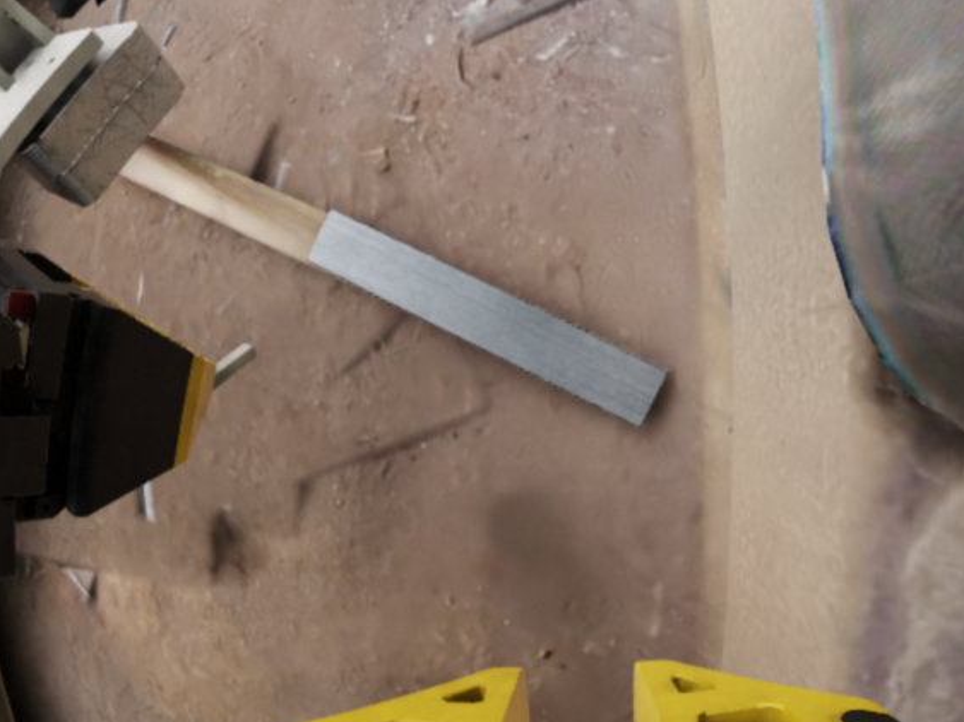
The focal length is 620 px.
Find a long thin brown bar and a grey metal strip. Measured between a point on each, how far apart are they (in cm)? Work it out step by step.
Long thin brown bar: pixel (298, 223), depth ≈ 24.6 cm
Grey metal strip: pixel (471, 320), depth ≈ 23.9 cm
Gap in the image plane ≈ 8.8 cm
Depth gap = 24.6 - 23.9 = 0.7 cm
Straight-line distance = √(gap in the image plane² + depth gap²) = √(8.8² + 0.7²) = 8.8 cm
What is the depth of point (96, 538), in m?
0.256
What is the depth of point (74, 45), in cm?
9.7
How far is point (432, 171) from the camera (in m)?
0.247
